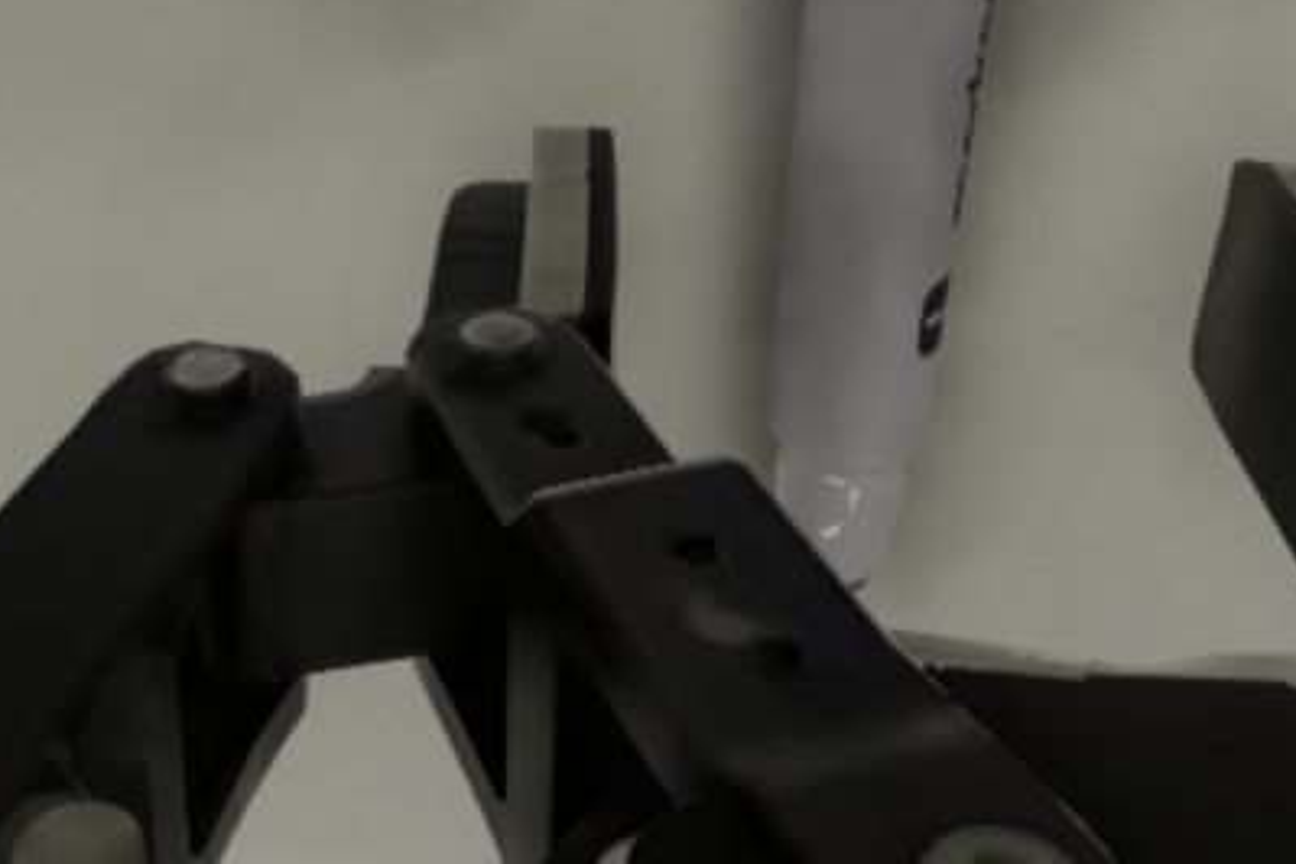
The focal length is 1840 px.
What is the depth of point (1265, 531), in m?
0.205
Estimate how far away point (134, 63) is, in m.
0.185
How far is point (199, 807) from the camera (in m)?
0.112
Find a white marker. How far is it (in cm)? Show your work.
Position in the image: (898, 183)
Edges: (799, 84), (977, 107)
Span in pixels = sqrt((977 - 799)^2 + (107 - 84)^2) = 179 px
Actual span ≈ 1.6 cm
Distance from the camera = focal length * actual span / span in pixels = 1840 * 1.6 / 179 = 16.4 cm
